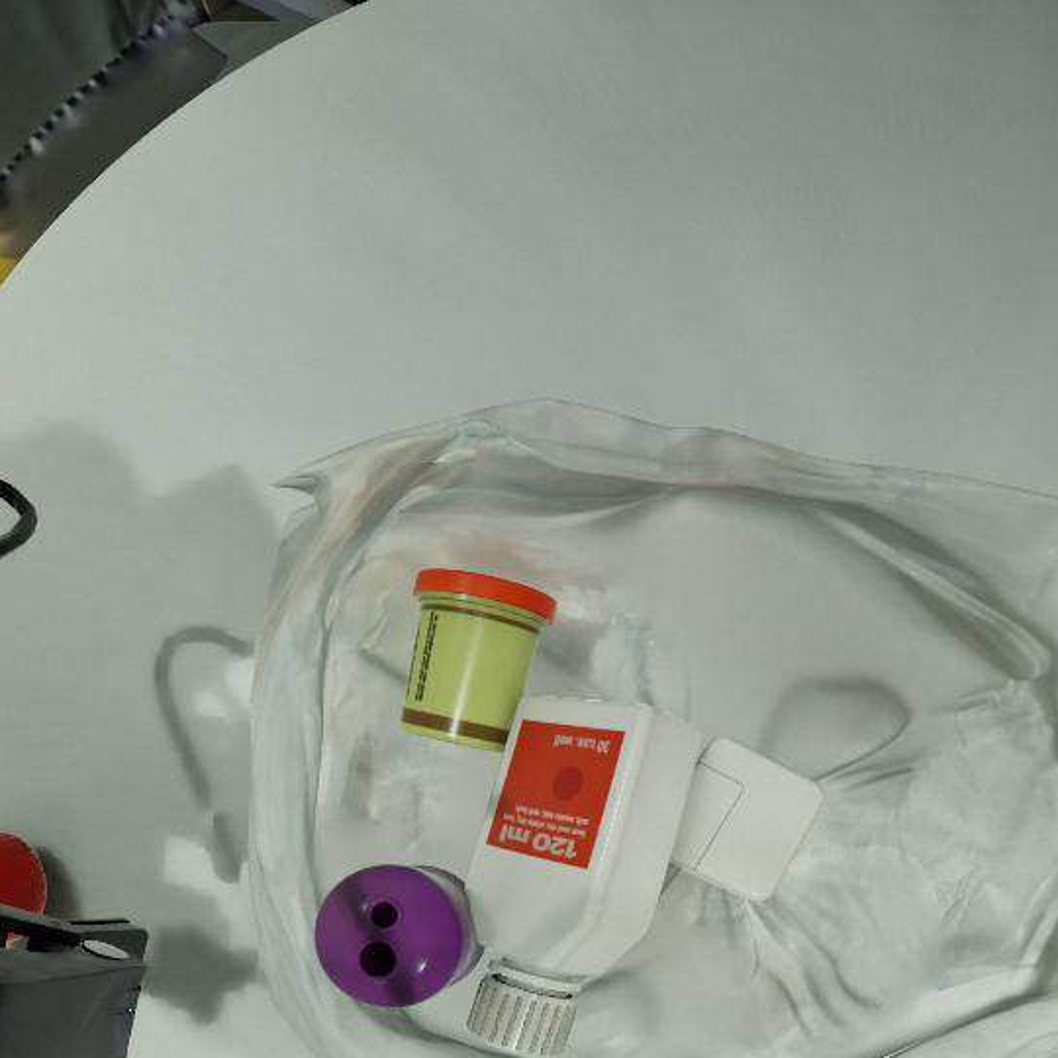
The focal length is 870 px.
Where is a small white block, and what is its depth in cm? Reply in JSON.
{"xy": [757, 816], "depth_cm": 24.9}
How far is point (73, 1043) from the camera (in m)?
0.115
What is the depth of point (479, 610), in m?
0.279
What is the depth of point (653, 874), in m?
0.235
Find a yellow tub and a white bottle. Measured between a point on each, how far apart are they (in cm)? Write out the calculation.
Yellow tub: at (453, 637), depth: about 27.7 cm
White bottle: at (559, 904), depth: about 22.5 cm
Difference in the image plane: about 7.6 cm
Depth difference = 27.7 - 22.5 = 5.2 cm
Total distance = sqrt(difference in the image plane^2 + depth difference^2) = sqrt(7.6^2 + 5.2^2) = 9.2 cm
